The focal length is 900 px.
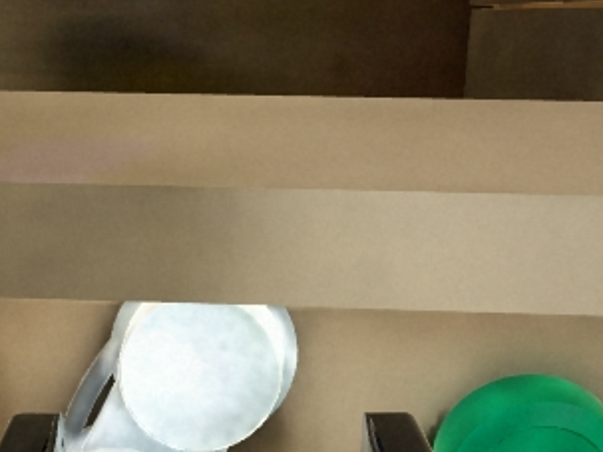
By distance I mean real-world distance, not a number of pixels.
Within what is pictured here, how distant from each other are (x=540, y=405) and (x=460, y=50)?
70.8 centimetres

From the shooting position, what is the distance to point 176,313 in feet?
0.467

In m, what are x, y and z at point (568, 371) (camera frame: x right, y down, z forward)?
(0.045, 0.025, 0.160)

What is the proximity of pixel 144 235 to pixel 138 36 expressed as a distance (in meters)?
0.768

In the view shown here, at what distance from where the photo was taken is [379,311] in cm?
15.6

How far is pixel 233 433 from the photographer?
0.481ft

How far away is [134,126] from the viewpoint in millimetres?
109

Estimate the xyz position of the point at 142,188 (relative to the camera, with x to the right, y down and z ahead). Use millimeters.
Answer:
(-13, -3, 73)

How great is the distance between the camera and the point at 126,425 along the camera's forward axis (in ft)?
0.497

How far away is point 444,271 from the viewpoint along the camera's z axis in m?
0.076

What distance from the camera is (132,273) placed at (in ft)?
0.244

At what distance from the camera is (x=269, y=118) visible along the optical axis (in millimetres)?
121

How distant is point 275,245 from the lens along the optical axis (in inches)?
2.93

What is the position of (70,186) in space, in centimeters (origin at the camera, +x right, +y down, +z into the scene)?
(-1.9, -0.3, 7.2)

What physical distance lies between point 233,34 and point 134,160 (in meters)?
0.749
